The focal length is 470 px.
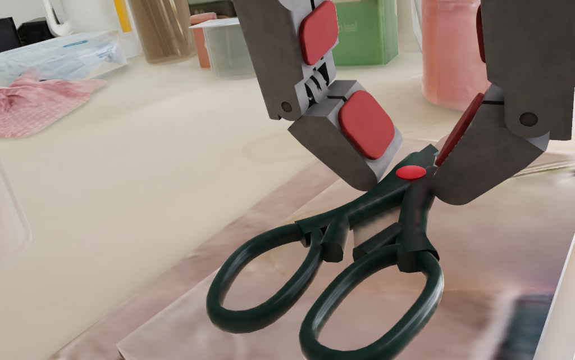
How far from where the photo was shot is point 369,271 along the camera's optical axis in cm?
17.6

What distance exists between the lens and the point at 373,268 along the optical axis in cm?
17.6

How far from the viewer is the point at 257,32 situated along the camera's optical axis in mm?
206

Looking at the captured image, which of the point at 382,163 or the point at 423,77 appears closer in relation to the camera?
the point at 382,163

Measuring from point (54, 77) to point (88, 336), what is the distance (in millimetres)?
696

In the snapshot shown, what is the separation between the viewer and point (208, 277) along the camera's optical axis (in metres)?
0.23

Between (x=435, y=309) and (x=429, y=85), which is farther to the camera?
(x=429, y=85)

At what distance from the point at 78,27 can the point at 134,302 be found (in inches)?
36.03

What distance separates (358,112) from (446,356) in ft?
0.38

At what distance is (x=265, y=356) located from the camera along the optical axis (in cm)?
17.8

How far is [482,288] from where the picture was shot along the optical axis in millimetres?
195

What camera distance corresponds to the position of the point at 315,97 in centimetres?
23.1

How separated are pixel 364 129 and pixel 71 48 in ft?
2.50

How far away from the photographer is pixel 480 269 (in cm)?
20.6

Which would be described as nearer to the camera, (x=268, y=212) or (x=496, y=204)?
(x=496, y=204)

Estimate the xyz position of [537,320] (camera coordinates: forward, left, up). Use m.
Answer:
(0.175, -0.092, -0.052)

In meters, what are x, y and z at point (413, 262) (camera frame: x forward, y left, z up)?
(0.177, -0.047, -0.031)
